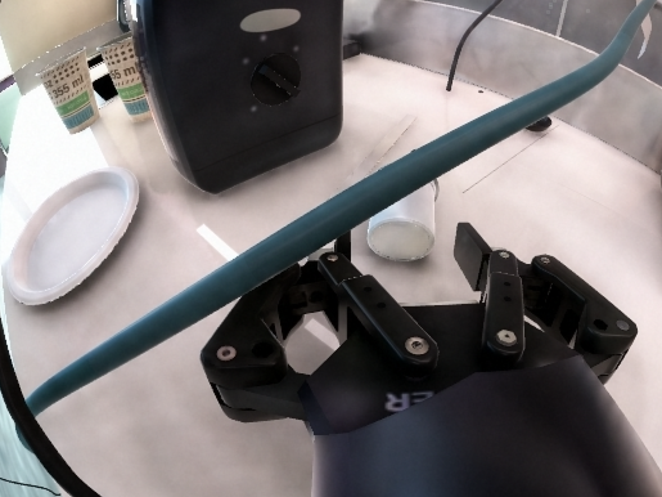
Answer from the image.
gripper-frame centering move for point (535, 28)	21 centimetres right, 18 centimetres up.
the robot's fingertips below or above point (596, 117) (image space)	Below.
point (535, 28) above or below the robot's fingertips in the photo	Above.
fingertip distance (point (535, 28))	35 centimetres.
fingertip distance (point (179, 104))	15 centimetres.
